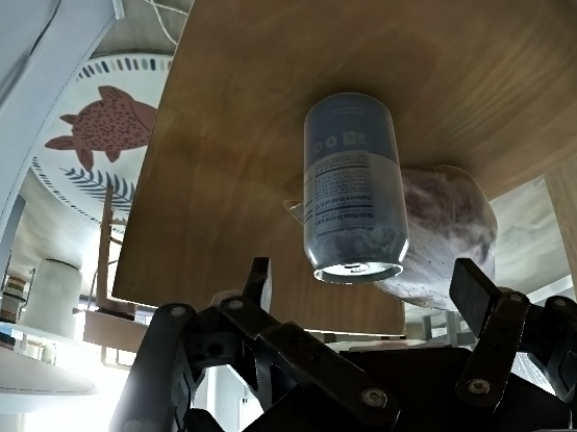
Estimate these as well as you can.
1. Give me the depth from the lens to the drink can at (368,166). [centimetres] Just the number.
20.2
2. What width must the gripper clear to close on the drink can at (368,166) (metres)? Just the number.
0.062
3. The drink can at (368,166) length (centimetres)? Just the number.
12.9
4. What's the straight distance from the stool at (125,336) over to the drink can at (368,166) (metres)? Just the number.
1.377
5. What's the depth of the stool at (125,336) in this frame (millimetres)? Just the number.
1170
